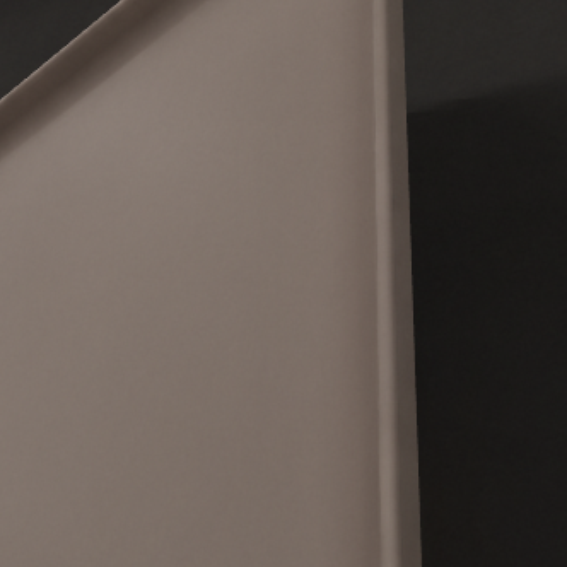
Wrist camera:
- Going by depth from the camera, is the spot at (146, 508) the nearer one relative to the spot at (125, 248)? Yes or no?
- Yes.
- Quick one: the spot at (308, 398) or the spot at (113, 417), which is farther out from the camera? Answer in a sentence.
- I think the spot at (113, 417).
- The spot at (224, 388) is how far from the camera? Tell me briefly.
- 0.227 meters from the camera.
- In this picture, how far from the camera is the spot at (202, 282)? Tell me briefly.
- 0.251 meters from the camera.
- The spot at (193, 178) from the spot at (224, 388), distance? Tell me briefly.
- Straight line: 0.070 meters.
- Guess how far the spot at (193, 178) is from the lens. Tell me briefly.
- Close to 0.276 meters.
